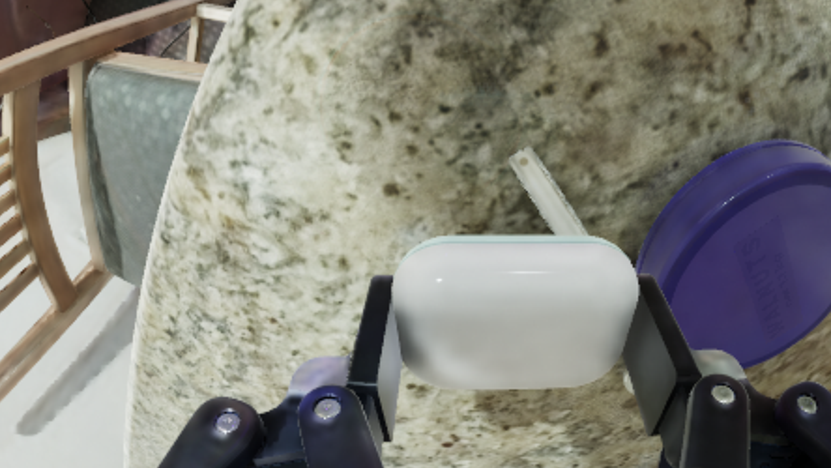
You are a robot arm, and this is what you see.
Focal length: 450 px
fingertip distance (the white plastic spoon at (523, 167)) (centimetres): 5.2
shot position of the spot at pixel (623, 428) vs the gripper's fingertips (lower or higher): lower
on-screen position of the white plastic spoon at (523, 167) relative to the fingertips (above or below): above
